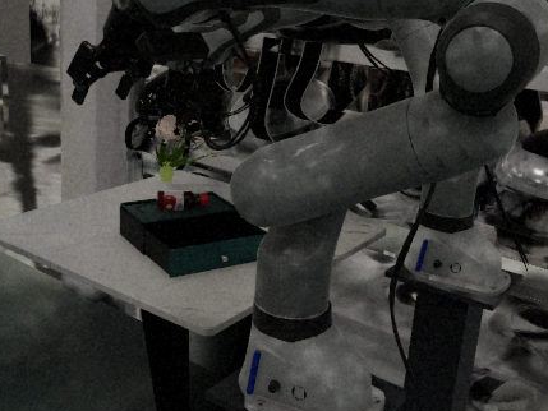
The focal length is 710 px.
i need the depth for the spot at pixel (x=442, y=175)
(Unit: feet)
2.8 ft.
In three-dimensional space, how far apart are the pink artificial flowers at (x=165, y=175) and the dark green drawer at (x=165, y=252)? (Unit: feet)
1.6 ft.
What is the distance between the camera and the pink artificial flowers at (x=165, y=175)? (Unit: feet)
6.3 ft.
Measure how much further back the silver container at (x=535, y=176) is relative to the spot at pixel (x=461, y=185). (Unit: feet)
1.1 ft.
